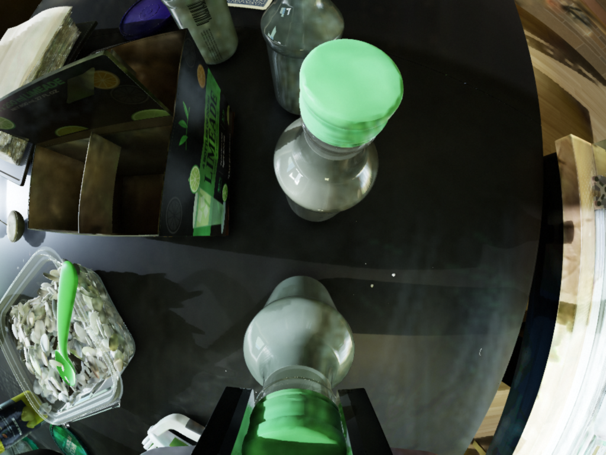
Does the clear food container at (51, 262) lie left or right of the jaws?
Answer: left
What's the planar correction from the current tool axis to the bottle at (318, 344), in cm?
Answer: right 0.7 cm / up 1.2 cm
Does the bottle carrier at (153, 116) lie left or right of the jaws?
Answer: left
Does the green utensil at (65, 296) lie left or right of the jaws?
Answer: left
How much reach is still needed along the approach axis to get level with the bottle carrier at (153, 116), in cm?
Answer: about 3.4 cm
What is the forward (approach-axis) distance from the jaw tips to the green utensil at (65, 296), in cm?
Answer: about 7.6 cm
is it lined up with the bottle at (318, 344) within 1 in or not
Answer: yes
